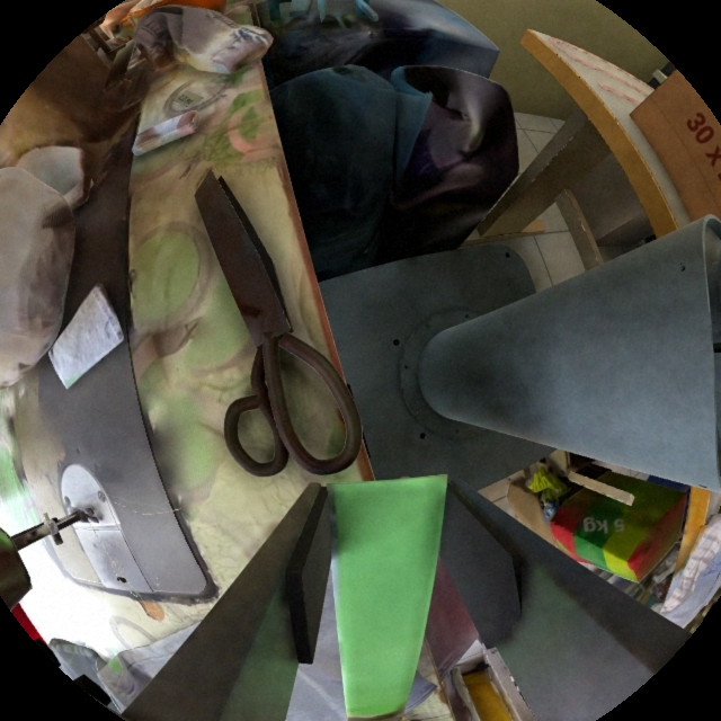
For alignment with the small pale gray block at (72, 358), how should the TCP move sideways and vertically in the tool frame?
1) 18.8 cm to the right / 5.9 cm down
2) 18.8 cm to the left / 5.9 cm down
3) 18.8 cm to the right / 5.9 cm up
4) 18.8 cm to the left / 5.9 cm up
4)
For alignment with the crumpled gray cloth at (251, 45), how should the TCP move sideways and vertically in the tool frame?
1) 9.6 cm to the right / 31.1 cm up
2) 9.6 cm to the left / 31.1 cm down
3) 9.6 cm to the right / 31.1 cm down
4) 9.6 cm to the left / 31.1 cm up
4)
For alignment with the dark brown scissors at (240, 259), how should the TCP move sideways and vertically in the tool frame?
1) 6.5 cm to the right / 10.6 cm down
2) 6.5 cm to the right / 10.6 cm up
3) 6.5 cm to the left / 10.6 cm up
4) 6.5 cm to the left / 10.6 cm down
3)
For alignment with the dark clothes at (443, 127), how should the TCP move sideways and vertically in the tool frame?
1) 10.2 cm to the left / 38.5 cm down
2) 10.2 cm to the right / 38.5 cm up
3) 10.2 cm to the right / 38.5 cm down
4) 10.2 cm to the left / 38.5 cm up
2)
if the hand moves 28 cm straight ahead, does it still fall short of the dark clothes
1) No
2) Yes
1)
Along the approach direction, how far is the dark brown scissors past the fingertips?
2.4 cm
